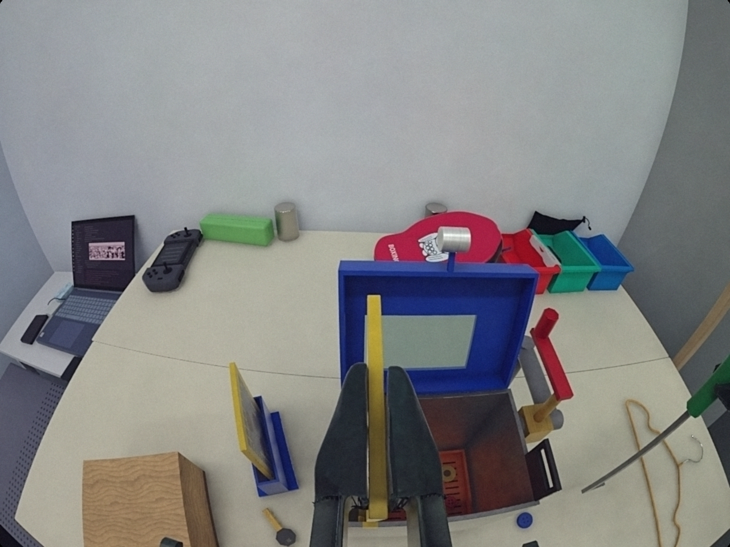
1. From the camera, how far is the spot at (392,494) in centimetres?
7.0
2. Depth reading at the spot at (226,313) in centimetres?
52.7
3. How far off is the silver metal cylinder at (284,220) from whoever took this picture in centimetres?
67.3
4. What distance is the spot at (584,312) from the camera at in centimetres?
53.6
